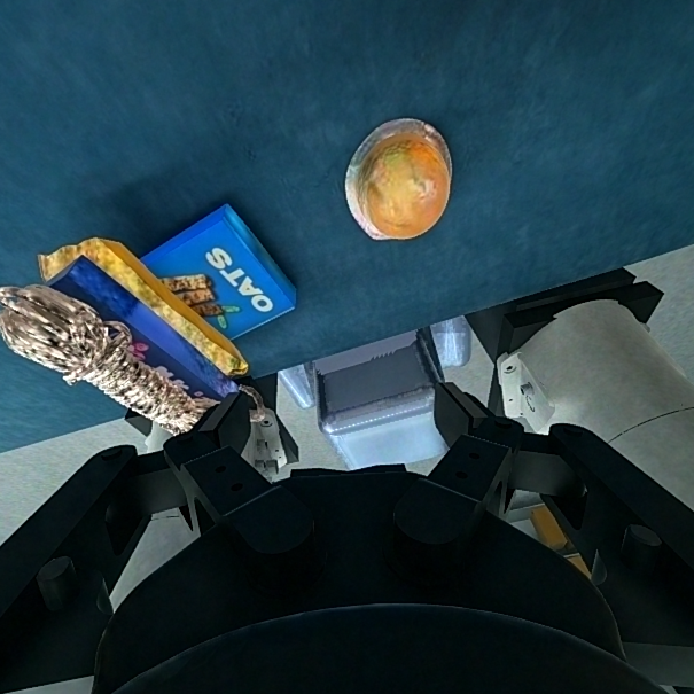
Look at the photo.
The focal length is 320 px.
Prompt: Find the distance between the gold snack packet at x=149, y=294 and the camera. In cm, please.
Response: Roughly 25.1 cm from the viewpoint.

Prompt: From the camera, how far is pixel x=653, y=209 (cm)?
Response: Maybe 32.7 cm.

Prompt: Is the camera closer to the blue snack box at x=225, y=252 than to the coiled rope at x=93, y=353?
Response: No

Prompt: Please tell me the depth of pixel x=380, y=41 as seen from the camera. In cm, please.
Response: It's about 21.7 cm away.

